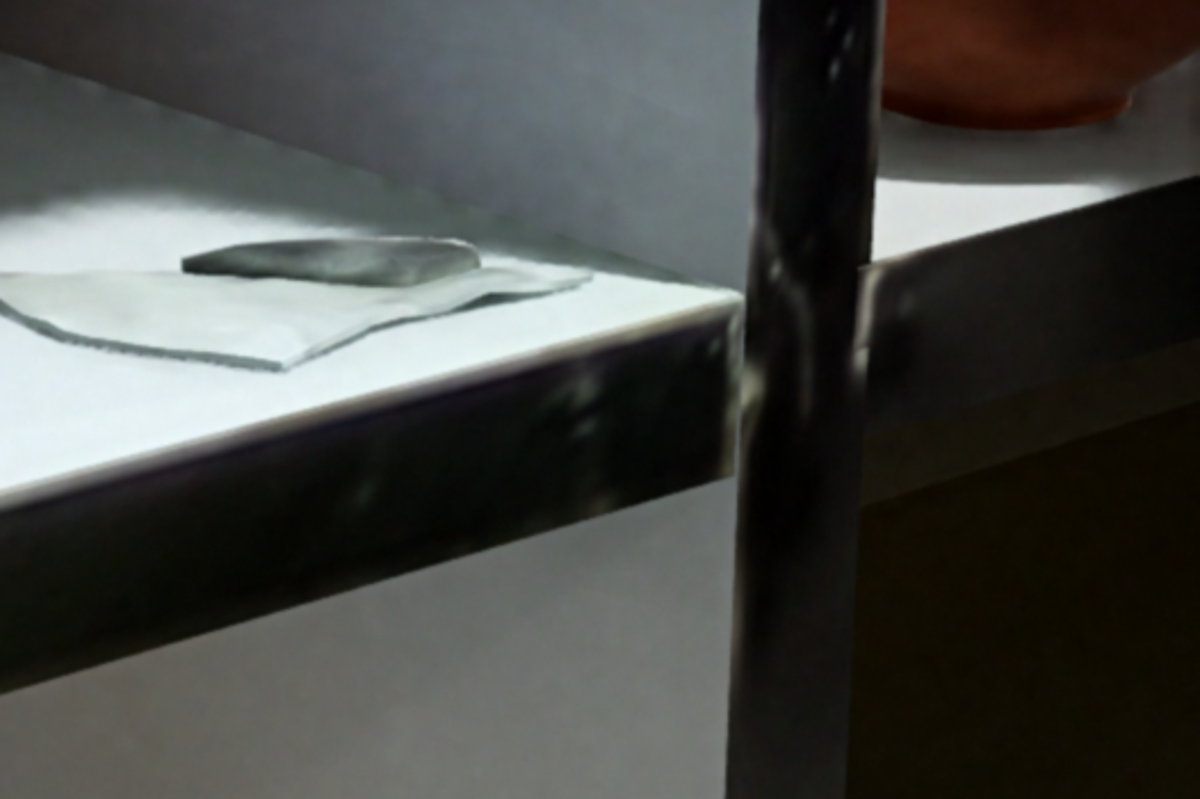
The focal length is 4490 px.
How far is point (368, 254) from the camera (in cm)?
60.5
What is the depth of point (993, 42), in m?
0.674
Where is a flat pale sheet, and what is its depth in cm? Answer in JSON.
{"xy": [272, 277], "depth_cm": 60.4}
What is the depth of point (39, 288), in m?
0.603
